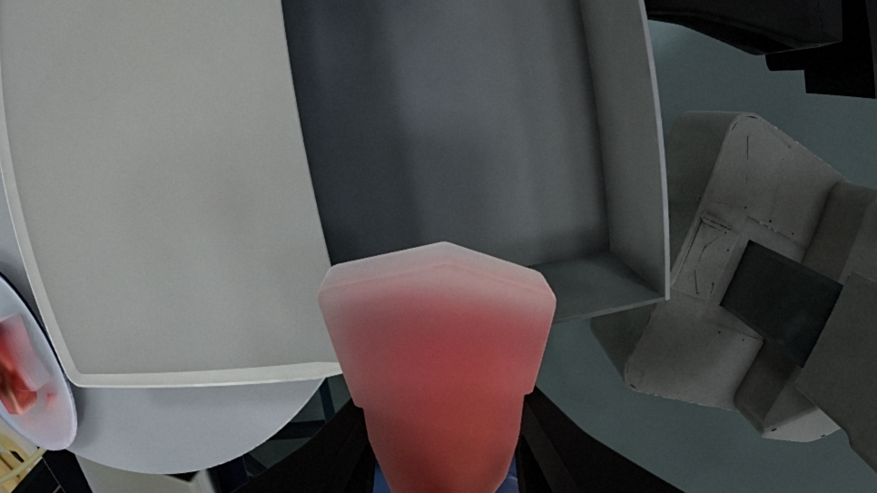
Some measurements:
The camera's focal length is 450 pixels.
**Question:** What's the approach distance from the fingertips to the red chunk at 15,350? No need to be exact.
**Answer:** 3 in

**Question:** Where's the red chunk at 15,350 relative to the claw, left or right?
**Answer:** left

